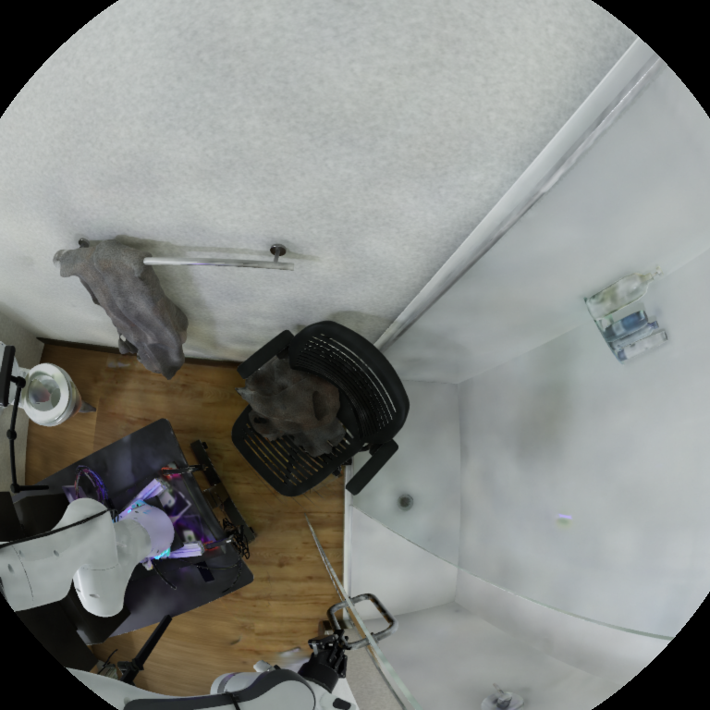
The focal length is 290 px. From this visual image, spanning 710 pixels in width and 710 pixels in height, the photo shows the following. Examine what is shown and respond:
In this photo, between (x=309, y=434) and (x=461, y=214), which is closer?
(x=461, y=214)

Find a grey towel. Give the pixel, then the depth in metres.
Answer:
(146, 334), 0.826 metres

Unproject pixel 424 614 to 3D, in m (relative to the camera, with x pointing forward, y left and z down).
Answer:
(1.288, -0.433, 1.610)

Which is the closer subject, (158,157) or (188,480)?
(158,157)

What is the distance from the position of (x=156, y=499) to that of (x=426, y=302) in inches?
39.96

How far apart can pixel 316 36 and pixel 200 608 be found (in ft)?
7.302

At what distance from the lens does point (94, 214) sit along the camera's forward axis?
45.7 centimetres

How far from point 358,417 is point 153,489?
0.777 m

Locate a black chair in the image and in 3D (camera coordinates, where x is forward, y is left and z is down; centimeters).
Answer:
(361,404), at (102.6, -2.4, 17.4)

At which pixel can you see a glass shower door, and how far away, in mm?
(348,602), 477 mm

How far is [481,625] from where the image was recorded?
1051mm

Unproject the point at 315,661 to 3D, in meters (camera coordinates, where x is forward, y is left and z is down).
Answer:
(0.325, 0.072, 0.562)

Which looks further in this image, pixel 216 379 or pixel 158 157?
pixel 216 379

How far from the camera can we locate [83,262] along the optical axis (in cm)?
48.2

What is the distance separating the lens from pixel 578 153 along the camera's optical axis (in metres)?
0.318

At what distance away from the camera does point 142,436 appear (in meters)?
0.752

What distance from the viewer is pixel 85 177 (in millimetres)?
350

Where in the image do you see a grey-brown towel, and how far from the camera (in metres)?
(291, 402), 1.074 metres

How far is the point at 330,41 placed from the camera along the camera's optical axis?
0.226m

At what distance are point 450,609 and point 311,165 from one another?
2.244 metres

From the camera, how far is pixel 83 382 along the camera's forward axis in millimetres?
1293
